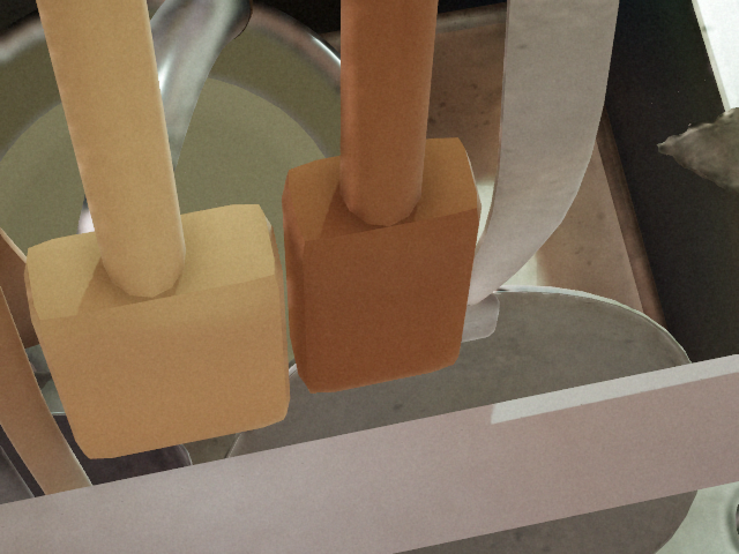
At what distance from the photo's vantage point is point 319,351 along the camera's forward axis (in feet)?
1.456

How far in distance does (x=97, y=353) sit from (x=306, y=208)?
0.171 feet

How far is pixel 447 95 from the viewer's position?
1.179m

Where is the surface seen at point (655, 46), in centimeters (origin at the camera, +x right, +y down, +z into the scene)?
(14.6, -11.8, 105.1)

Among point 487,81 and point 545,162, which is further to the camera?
point 487,81

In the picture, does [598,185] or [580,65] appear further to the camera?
[598,185]

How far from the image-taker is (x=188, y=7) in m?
0.632

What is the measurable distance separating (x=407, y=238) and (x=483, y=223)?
753 millimetres

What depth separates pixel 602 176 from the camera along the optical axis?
1.158m

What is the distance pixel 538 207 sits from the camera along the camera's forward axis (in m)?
0.419

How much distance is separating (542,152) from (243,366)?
8.2 cm

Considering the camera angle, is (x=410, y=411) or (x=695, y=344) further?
(x=695, y=344)

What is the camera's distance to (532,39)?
0.363 metres

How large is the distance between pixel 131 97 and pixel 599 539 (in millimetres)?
409

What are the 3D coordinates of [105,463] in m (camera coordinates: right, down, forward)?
(-0.075, 0.053, 0.585)

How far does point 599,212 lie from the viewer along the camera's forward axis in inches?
45.24

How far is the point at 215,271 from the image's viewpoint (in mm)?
393
